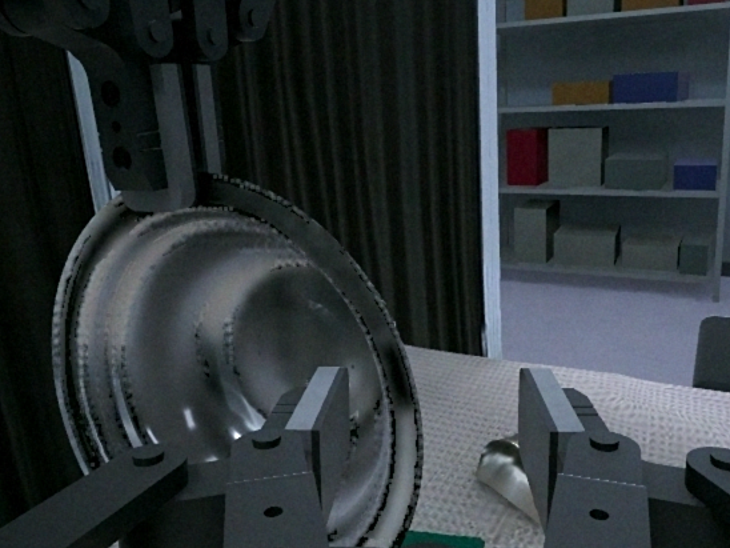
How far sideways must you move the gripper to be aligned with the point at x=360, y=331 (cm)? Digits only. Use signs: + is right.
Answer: -2.4
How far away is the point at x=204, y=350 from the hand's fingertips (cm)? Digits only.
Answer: 12.0
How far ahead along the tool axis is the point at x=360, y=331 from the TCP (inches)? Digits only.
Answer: 2.5
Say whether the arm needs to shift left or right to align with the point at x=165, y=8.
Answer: left
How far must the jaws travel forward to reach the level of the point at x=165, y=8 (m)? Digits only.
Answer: 0.021
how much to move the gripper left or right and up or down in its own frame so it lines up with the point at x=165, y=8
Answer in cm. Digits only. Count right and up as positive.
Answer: (-6.6, 9.5)
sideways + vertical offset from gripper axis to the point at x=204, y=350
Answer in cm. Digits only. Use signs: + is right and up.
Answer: (-8.5, -1.3)
